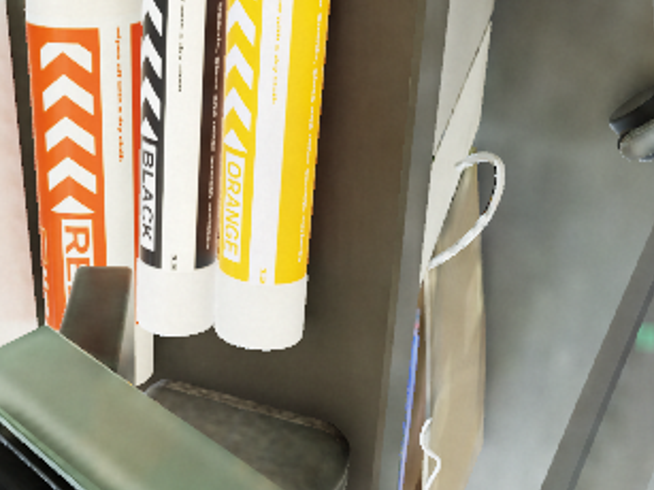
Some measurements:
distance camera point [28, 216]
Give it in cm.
about 26.4 cm
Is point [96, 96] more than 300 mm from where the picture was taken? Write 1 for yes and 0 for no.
0
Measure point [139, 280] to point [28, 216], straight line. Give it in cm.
about 2.8 cm
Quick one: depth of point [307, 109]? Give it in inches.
about 9.2 in
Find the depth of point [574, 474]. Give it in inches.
about 11.2 in
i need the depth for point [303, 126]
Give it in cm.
about 23.5 cm
